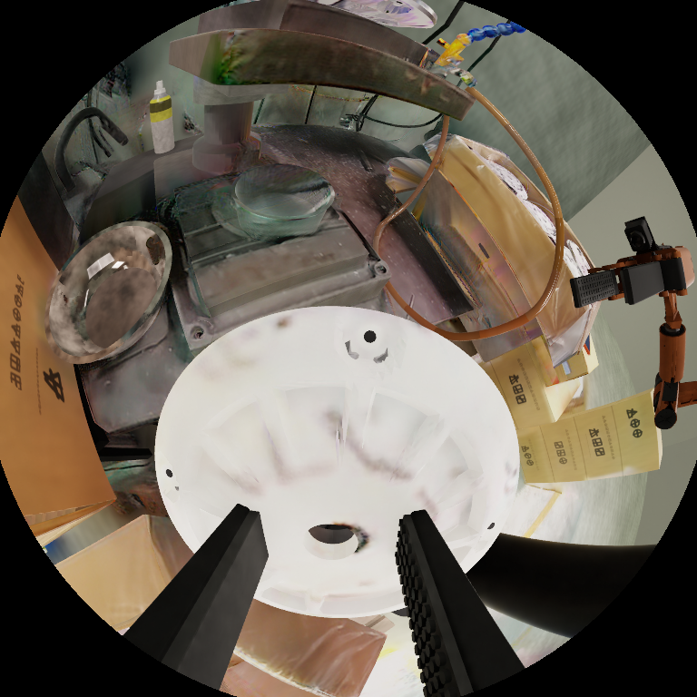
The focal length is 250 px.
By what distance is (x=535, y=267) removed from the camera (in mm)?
323

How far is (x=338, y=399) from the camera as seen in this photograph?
0.067m

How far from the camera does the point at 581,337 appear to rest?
0.326 metres

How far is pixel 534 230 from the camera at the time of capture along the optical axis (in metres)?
0.320

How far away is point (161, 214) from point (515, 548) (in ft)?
2.630

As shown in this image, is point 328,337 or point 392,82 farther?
point 392,82

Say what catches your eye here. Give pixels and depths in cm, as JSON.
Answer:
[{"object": "metal bowl", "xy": [100, 316], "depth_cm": 24.0}, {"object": "curved metal slab", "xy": [440, 94], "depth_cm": 11.5}, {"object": "white yellow bottle", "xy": [165, 143], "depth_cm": 37.8}, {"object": "orange-brown hose", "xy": [544, 297], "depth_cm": 20.1}]

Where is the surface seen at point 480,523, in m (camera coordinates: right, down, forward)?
(0.045, 0.059, 0.063)

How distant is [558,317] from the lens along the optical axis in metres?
0.317

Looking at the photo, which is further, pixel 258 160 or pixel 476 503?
pixel 258 160

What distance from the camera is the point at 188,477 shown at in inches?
2.49

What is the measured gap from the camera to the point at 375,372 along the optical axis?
0.209 feet

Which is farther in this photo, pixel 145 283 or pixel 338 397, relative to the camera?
pixel 145 283

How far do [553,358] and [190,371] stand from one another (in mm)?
512

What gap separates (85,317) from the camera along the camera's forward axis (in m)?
0.230

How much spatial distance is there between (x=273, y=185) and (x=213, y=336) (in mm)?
241

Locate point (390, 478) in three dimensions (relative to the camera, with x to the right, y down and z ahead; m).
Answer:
(0.011, 0.035, 0.060)

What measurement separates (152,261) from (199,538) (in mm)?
380
